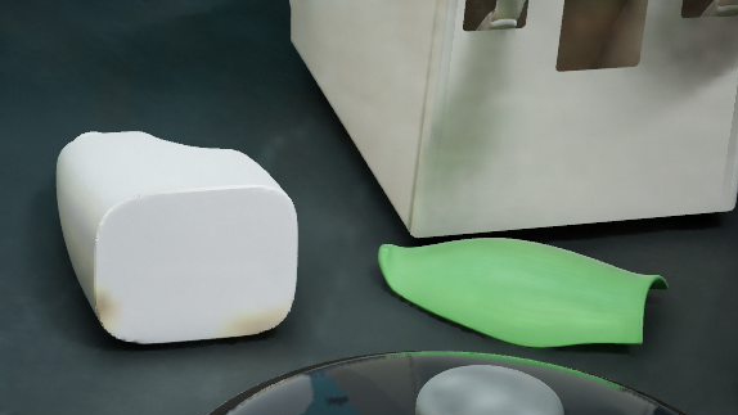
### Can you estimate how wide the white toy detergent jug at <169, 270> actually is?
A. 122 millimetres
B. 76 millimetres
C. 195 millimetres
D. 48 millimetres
D. 48 millimetres

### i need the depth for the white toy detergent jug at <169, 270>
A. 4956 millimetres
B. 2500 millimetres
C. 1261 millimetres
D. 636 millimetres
D. 636 millimetres

